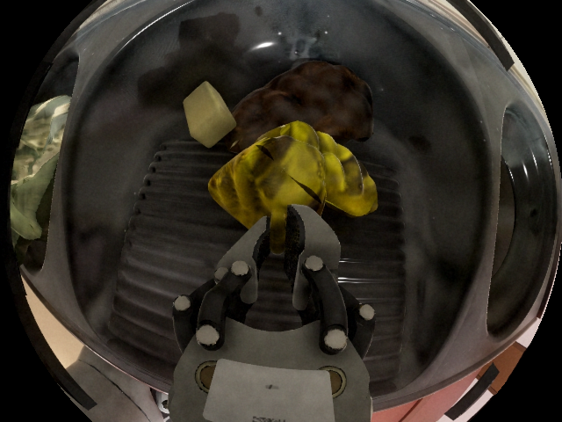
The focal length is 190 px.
the surface at <453, 106> depth (from camera)	0.134 metres
camera range to the dark basin @ <479, 301>	0.118 metres
distance from camera to the pale yellow block @ <211, 108>	0.178 metres
